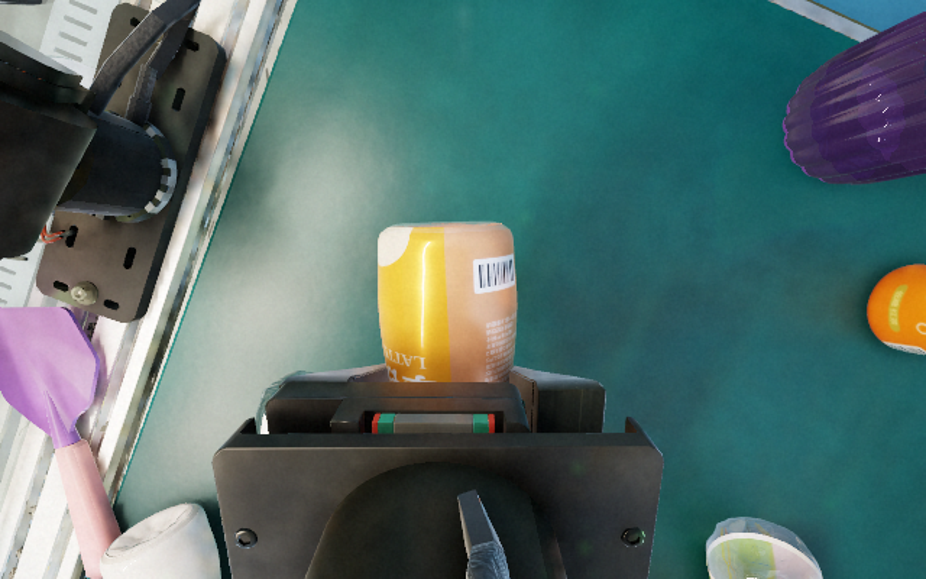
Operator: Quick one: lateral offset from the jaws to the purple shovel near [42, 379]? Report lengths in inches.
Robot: Left 11 inches.
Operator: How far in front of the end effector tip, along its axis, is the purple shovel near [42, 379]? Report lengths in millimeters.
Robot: About 80 millimeters.
